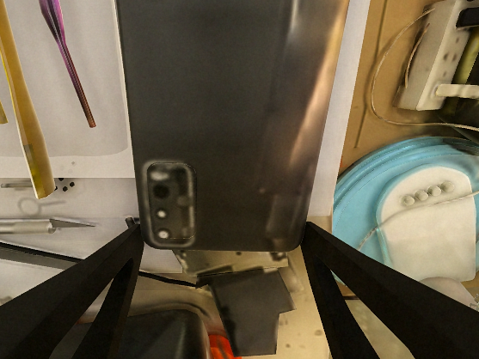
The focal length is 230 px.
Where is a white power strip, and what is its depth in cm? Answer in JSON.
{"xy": [439, 41], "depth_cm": 25.8}
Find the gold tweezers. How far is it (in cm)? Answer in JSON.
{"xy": [28, 116], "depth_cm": 9.2}
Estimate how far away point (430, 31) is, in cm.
26.6
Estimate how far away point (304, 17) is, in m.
0.08
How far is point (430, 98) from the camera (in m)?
0.28
